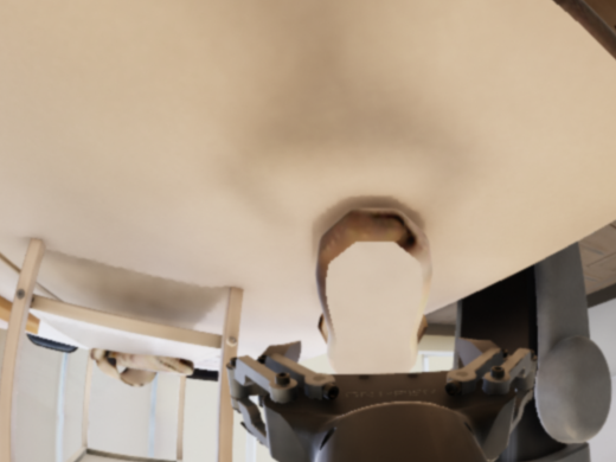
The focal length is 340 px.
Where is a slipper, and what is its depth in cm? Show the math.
Pixel: (392, 276)
Edges: (317, 291), (430, 291)
Apparent span = 430 - 317 = 113 px
Real span ≈ 8.6 cm
Distance = focal length · real span / apparent span = 340 · 8.6 / 113 = 25.9 cm
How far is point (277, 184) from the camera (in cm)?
19.8
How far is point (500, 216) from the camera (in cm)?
23.1
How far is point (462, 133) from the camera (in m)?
0.158
